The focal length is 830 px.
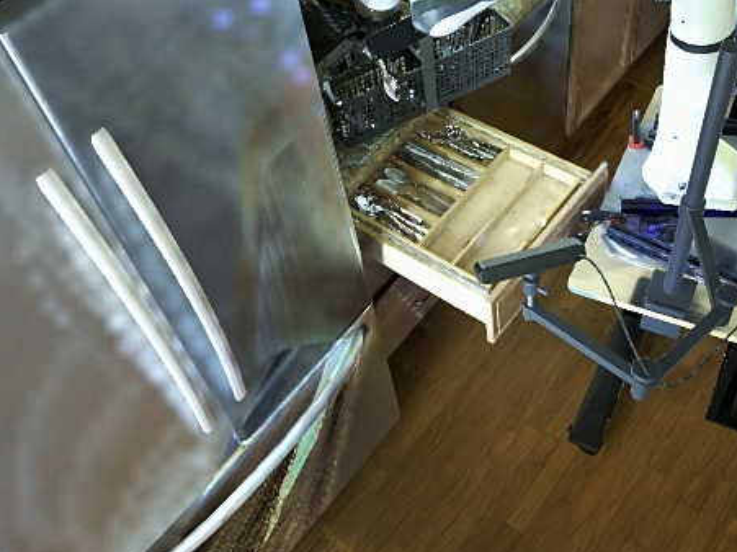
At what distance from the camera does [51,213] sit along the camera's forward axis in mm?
1109

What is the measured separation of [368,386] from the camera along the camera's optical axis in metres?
2.191

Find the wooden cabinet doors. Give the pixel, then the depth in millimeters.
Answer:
[590,80], 2903 millimeters

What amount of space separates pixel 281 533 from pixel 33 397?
42.91 inches

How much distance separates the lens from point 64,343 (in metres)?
1.246

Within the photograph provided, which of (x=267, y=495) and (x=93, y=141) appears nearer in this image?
(x=93, y=141)

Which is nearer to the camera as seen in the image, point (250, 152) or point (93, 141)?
point (93, 141)

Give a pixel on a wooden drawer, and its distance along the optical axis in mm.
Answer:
[517,216], 1934 mm

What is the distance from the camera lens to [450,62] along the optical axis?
1990mm

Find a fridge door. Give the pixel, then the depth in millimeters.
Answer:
(177,92), 1179 millimeters

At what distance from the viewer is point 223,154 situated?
51.90 inches

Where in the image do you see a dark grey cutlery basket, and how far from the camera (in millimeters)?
(420,79), 1924 millimeters

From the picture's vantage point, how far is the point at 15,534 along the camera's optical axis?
137.5 centimetres

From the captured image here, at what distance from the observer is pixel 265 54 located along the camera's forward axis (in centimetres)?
128.8

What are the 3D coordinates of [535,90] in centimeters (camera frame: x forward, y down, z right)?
(256.8, -58.2, 52.3)

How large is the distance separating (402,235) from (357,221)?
0.114 meters

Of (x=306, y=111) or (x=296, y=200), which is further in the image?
(x=296, y=200)

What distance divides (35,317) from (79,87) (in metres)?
0.344

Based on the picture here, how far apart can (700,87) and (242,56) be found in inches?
32.91

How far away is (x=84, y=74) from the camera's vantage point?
1042mm

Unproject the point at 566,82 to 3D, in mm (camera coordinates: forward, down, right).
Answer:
(2734, -647, 660)
